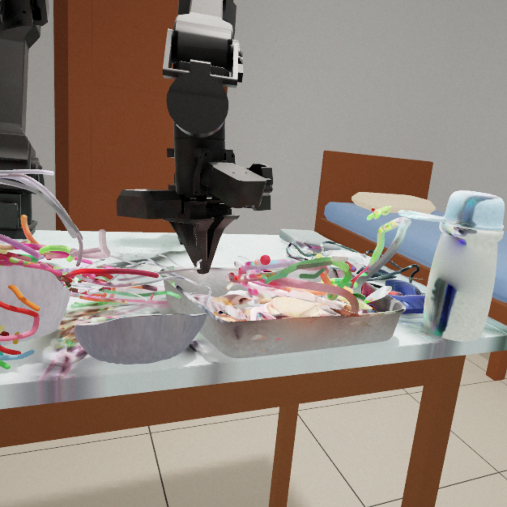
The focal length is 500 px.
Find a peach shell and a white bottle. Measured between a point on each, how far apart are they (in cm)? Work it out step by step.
Peach shell: at (298, 304), depth: about 57.0 cm
White bottle: at (459, 285), depth: about 60.5 cm
Offset in the image plane: about 19.3 cm
Depth offset = 60.5 - 57.0 = 3.5 cm
Straight-line distance = sqrt(offset in the image plane^2 + depth offset^2) = sqrt(19.3^2 + 3.5^2) = 19.6 cm
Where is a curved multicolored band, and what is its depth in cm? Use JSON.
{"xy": [377, 262], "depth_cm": 58.0}
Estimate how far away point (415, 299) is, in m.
0.702
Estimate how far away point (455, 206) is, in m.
0.605
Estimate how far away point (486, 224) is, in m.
0.592
